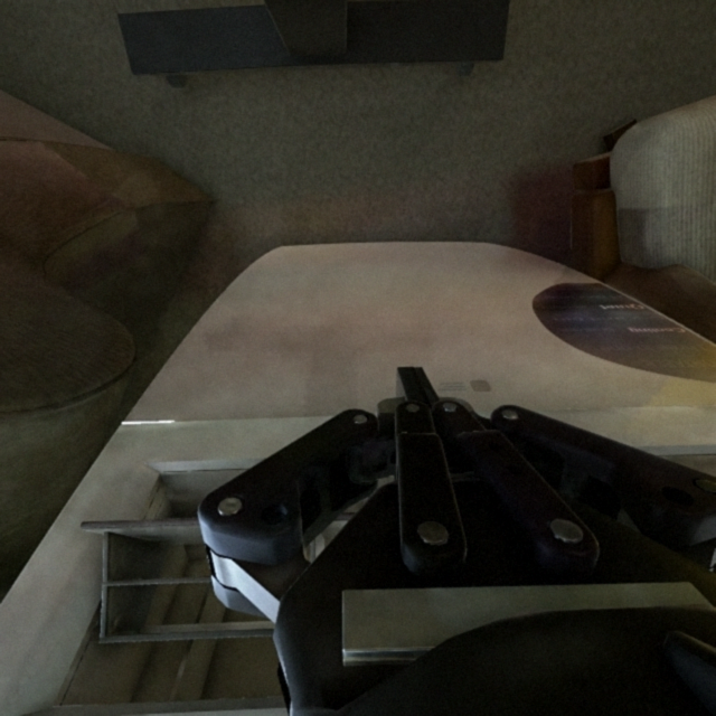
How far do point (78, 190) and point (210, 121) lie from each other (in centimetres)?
37.8

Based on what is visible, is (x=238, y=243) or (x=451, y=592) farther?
(x=238, y=243)

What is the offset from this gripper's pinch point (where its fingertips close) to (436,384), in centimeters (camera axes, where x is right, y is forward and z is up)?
(3.1, 8.5, -0.5)

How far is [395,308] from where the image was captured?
1.191ft

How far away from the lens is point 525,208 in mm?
790

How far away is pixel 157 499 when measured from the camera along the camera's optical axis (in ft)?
0.646

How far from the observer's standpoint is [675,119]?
386 millimetres

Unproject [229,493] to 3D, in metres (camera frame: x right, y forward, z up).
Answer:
(-0.030, 0.087, -0.032)

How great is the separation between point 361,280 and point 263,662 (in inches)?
14.18

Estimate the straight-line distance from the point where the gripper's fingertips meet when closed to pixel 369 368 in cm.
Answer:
10.3

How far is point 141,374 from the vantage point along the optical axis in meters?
0.938

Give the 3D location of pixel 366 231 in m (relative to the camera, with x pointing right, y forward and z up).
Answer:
(0.018, 0.801, 0.274)

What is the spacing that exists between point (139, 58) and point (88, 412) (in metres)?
0.637

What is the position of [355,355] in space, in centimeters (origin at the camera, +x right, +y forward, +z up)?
(-0.2, 28.8, 0.2)

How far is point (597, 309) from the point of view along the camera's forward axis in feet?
1.167

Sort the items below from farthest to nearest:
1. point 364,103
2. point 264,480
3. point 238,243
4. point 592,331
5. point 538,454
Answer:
point 238,243, point 364,103, point 592,331, point 538,454, point 264,480

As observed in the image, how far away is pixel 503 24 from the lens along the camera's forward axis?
583 millimetres

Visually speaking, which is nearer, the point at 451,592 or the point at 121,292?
the point at 451,592

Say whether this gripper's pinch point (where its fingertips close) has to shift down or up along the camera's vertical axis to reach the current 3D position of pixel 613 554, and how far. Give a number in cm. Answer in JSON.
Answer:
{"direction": "down", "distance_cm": 2.5}

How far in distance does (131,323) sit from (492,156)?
77.8 centimetres

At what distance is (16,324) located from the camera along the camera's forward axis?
9.59 inches

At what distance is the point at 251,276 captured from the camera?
0.471m

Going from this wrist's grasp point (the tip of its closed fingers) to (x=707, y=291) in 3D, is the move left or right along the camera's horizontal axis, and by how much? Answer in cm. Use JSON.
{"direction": "right", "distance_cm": 33.3}

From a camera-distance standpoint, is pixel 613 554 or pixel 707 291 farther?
pixel 707 291

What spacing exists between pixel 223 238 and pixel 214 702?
809 millimetres

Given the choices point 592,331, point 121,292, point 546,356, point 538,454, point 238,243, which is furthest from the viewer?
point 238,243

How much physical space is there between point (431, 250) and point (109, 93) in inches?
26.04
